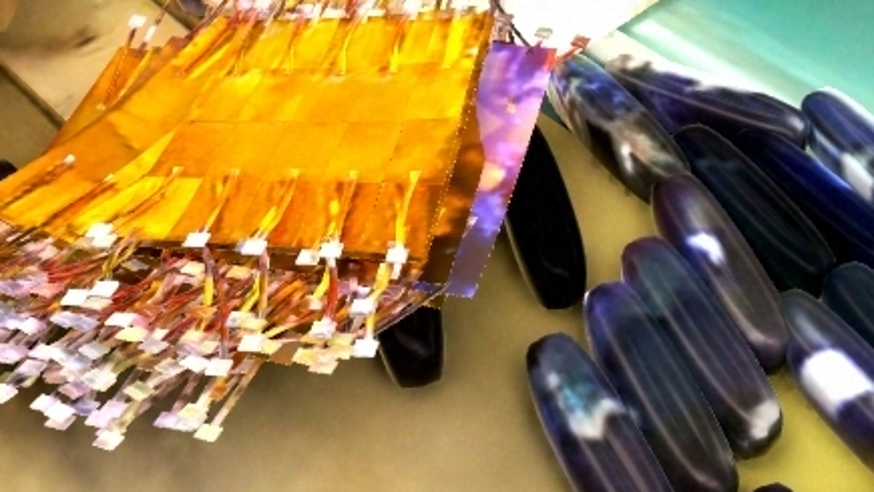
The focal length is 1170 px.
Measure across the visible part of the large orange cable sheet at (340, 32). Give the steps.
True span ≈ 11.2 cm
Opposite edges: (237, 32), (483, 32)
Span in the image = 483 - 237 = 246 px
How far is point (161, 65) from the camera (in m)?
0.53
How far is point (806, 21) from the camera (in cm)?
64.1
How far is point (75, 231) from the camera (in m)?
0.44
